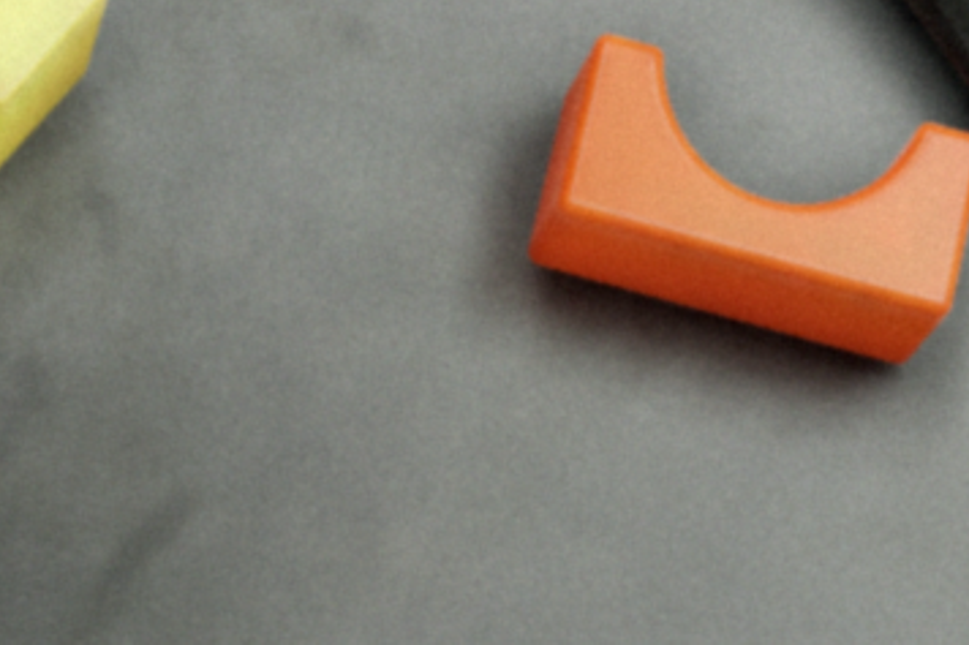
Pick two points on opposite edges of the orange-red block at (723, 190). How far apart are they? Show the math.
Physical size ≈ 6.2 cm
Edges: (555, 144), (960, 256)
Size in pixels = √((960 - 555)² + (256 - 144)²) = 420 px
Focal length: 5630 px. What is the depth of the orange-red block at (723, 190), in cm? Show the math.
Depth = focal length · physical size / size in pixels = 5630 · 6.2 / 420 = 83.1 cm
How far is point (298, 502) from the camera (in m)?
0.850
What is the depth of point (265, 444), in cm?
85.2
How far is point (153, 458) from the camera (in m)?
0.850
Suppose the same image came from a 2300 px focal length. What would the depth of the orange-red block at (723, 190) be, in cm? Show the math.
Depth = focal length · physical size / size in pixels = 2300 · 6.2 / 420 = 34.0 cm
